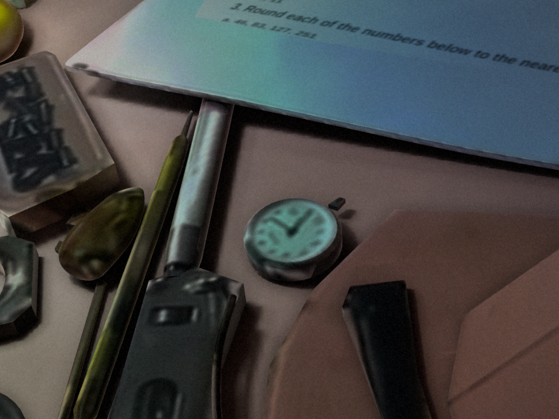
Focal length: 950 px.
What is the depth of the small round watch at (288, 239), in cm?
24.0
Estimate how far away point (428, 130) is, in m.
0.26
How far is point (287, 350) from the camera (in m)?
0.21
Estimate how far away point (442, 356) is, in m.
0.21
